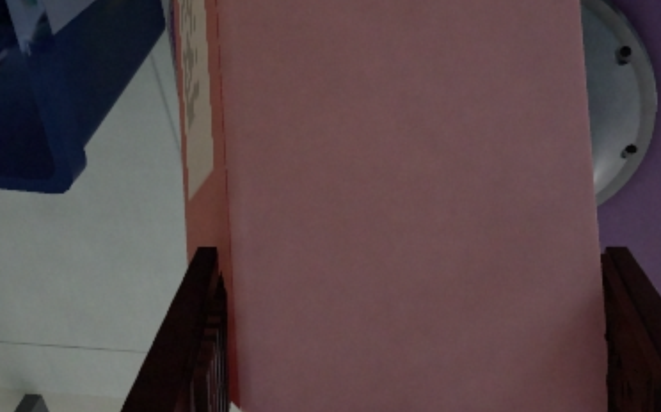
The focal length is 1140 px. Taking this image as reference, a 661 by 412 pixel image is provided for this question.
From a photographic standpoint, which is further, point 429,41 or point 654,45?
point 654,45

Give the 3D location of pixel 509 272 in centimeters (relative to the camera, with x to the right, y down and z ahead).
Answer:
(2.9, 1.1, 18.5)

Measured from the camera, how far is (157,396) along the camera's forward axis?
0.154 metres

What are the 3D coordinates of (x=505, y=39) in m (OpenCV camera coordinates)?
(0.029, -0.027, 0.188)

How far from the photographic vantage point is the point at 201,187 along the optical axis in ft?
0.745

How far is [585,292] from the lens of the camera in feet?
0.613

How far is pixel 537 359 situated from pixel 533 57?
0.163 feet

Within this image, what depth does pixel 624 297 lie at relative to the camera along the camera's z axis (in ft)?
0.596

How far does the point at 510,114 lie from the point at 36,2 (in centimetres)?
88.0

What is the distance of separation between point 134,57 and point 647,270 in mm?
584

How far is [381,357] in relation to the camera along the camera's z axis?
0.180 metres

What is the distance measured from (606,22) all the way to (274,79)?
699 millimetres

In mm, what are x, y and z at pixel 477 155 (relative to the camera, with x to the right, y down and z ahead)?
(24, -8, 185)

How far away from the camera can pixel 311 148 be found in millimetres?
180

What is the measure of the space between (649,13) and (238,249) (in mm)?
717

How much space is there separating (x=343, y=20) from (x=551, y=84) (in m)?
0.036

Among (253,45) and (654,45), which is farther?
(654,45)

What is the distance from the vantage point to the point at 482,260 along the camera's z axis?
18.4 cm

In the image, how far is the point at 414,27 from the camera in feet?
0.607

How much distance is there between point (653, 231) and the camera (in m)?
0.951
